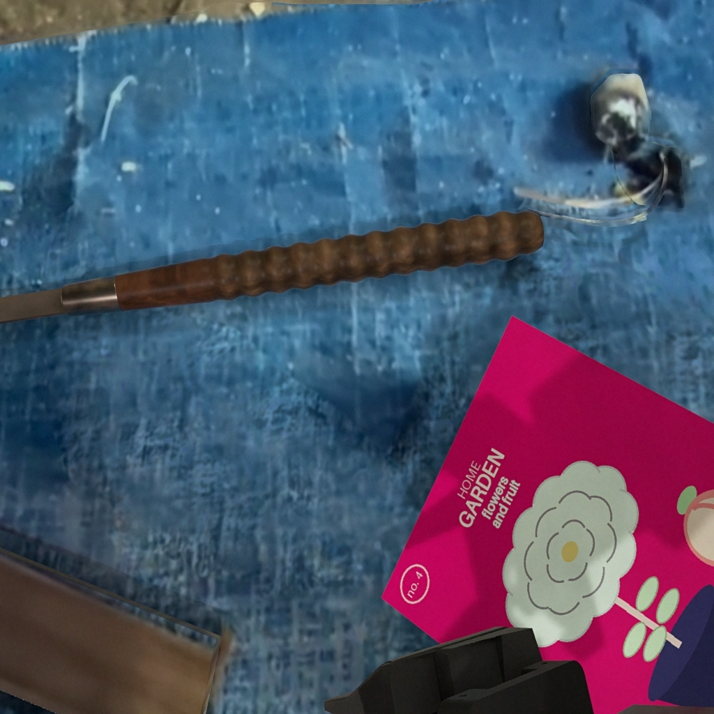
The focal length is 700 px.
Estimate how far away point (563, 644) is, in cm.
36.0
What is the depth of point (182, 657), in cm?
42.8
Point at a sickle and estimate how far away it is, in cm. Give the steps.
Position in the image: (175, 284)
Edges: (267, 247), (274, 292)
Apparent span = √((274 - 267)² + (292 - 247)²) = 46 px
Actual span ≈ 3.2 cm
Depth = focal length × actual span / apparent span = 700 × 3.2 / 46 = 48.7 cm
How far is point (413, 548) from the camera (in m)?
0.38
